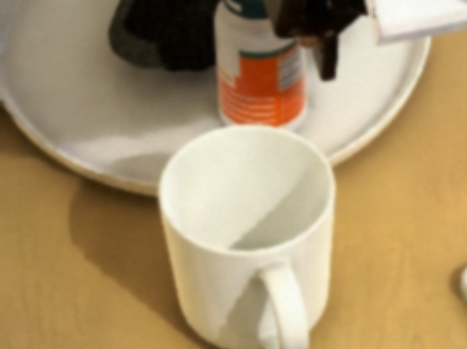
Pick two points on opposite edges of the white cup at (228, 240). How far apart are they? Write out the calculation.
True span ≈ 8.8 cm
Edges: (166, 236), (331, 247)
Apparent span = sqrt((331 - 166)^2 + (247 - 236)^2) = 165 px
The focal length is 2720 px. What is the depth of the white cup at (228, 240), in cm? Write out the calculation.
Depth = focal length * true span / apparent span = 2720 * 8.8 / 165 = 145.1 cm
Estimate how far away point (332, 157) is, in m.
1.541
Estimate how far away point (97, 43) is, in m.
1.614
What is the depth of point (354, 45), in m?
1.619
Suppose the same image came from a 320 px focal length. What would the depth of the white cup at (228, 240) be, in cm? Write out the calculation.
Depth = focal length * true span / apparent span = 320 * 8.8 / 165 = 17.1 cm
